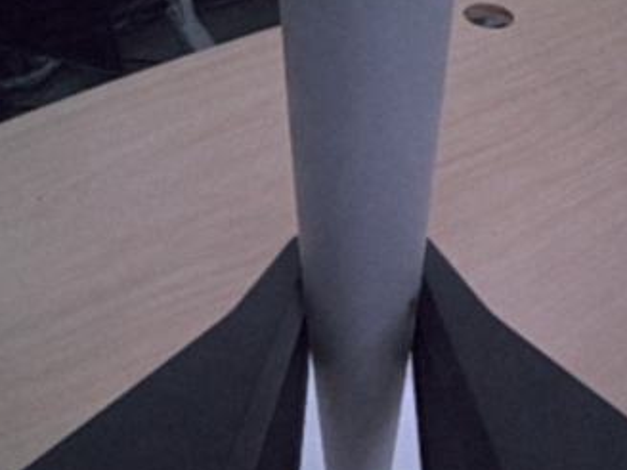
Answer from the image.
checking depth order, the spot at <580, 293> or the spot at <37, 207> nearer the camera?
The spot at <580, 293>

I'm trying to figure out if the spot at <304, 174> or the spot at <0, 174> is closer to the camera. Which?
The spot at <304, 174>

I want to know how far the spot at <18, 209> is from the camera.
42.3 cm

